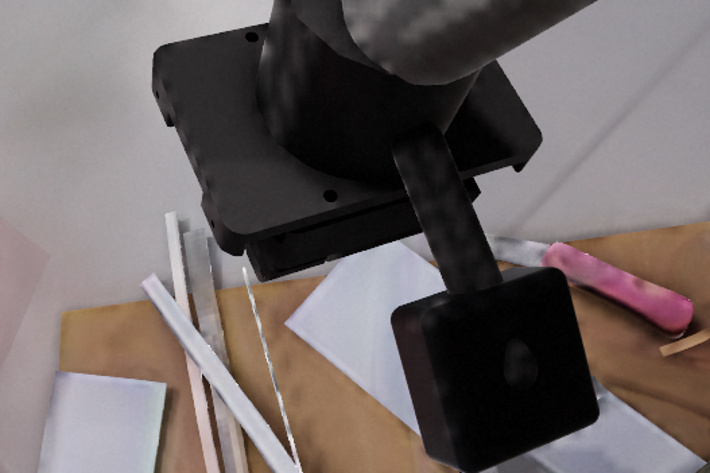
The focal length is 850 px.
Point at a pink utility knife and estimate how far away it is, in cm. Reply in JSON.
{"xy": [573, 262], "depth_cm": 40.2}
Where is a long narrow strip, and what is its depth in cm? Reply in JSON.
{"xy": [247, 418], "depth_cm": 41.1}
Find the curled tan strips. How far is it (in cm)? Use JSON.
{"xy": [668, 348], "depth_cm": 38.5}
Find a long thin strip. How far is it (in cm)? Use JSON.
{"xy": [201, 419], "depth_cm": 42.8}
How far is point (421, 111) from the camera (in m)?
0.209
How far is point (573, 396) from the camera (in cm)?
21.1
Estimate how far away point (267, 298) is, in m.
0.445
